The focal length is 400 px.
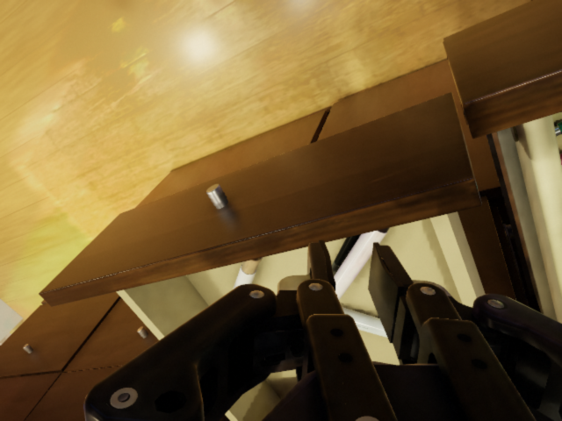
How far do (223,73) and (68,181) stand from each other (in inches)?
38.45

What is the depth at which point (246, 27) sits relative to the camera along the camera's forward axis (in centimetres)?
122.1

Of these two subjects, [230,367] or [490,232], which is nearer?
[230,367]

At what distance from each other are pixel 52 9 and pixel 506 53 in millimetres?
1591

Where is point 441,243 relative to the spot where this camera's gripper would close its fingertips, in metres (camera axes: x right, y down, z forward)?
(0.075, -0.003, 0.084)

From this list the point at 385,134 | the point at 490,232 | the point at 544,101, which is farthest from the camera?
the point at 490,232

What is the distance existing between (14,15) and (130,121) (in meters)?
0.519

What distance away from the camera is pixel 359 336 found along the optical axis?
91 mm

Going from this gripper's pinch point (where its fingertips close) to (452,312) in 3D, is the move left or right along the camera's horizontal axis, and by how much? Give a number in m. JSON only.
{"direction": "right", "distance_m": 0.020}

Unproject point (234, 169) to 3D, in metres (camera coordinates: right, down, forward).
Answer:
(-0.141, -0.125, 1.209)

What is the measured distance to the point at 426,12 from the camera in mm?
1076

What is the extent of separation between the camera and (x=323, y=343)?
0.088 metres

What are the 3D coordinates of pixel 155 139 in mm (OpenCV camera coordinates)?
(-491, -277, 1551)

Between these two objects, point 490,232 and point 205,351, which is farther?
point 490,232

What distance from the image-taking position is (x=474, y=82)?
0.174m

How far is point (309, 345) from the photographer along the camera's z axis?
9.5cm

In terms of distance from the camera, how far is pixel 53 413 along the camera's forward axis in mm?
612

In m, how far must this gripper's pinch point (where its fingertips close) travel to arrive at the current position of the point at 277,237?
0.071

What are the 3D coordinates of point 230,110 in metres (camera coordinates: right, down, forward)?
(-0.178, -0.352, 1.396)

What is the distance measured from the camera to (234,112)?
54.97 inches

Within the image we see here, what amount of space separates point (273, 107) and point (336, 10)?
36.1cm

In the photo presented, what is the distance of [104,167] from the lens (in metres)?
1.702

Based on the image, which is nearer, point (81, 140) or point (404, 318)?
point (404, 318)

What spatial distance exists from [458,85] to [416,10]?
3.492ft

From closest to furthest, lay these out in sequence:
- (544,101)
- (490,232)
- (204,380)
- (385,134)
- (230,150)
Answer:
(204,380) → (544,101) → (385,134) → (490,232) → (230,150)

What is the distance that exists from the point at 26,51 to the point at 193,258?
1.630 metres

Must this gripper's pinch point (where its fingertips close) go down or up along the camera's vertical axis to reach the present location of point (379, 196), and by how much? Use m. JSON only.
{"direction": "up", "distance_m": 0.031}
